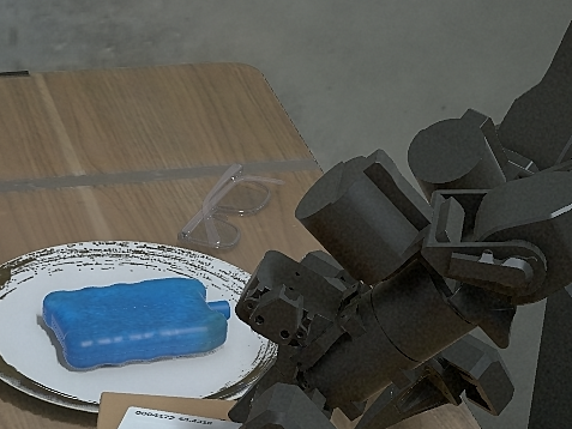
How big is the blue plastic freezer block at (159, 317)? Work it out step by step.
Actual span ≈ 14.3 cm
Opposite edges: (54, 331), (230, 309)
Span in pixels = √((230 − 54)² + (331 − 309)²) = 177 px
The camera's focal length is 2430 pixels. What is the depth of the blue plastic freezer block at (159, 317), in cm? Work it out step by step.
Distance = focal length × actual span ÷ span in pixels = 2430 × 14.3 ÷ 177 = 196.3 cm
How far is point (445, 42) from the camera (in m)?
2.433
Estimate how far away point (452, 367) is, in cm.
171.6
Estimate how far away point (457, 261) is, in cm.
145.8
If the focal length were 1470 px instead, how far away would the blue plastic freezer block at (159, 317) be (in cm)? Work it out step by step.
Distance = focal length × actual span ÷ span in pixels = 1470 × 14.3 ÷ 177 = 118.8 cm
